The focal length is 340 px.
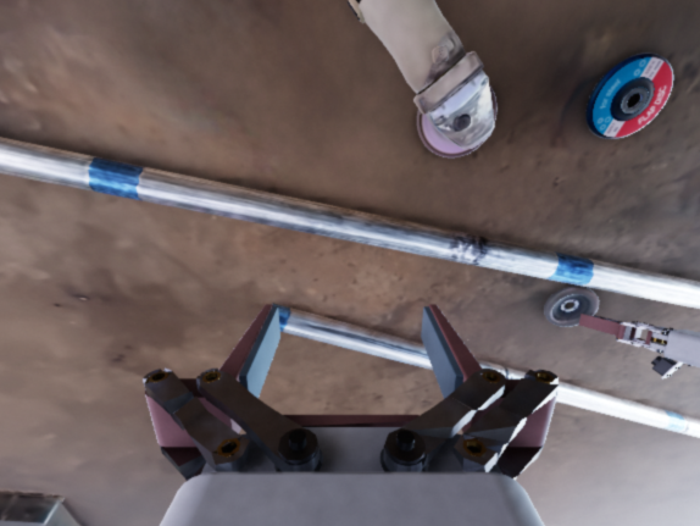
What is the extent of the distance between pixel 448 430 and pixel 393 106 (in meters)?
0.400

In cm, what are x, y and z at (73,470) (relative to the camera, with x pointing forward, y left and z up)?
(95.9, 80.5, -60.5)

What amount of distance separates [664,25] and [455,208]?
0.285 metres

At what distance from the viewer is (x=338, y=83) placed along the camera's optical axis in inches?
15.71

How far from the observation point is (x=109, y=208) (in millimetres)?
485

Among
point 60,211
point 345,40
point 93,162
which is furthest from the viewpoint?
point 60,211

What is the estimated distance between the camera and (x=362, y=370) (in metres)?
0.710

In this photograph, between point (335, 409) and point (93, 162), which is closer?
point (93, 162)

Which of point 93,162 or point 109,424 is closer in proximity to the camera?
point 93,162

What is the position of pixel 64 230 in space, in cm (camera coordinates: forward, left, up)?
(50.5, 42.9, 4.9)

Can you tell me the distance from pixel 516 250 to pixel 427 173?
178 mm

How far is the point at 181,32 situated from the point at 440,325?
41.5 centimetres

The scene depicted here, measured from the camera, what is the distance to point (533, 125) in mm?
429

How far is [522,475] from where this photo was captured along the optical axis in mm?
1023

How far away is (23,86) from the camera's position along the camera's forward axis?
1.298 feet

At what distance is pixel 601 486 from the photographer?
3.545 feet

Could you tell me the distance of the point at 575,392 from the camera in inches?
28.04
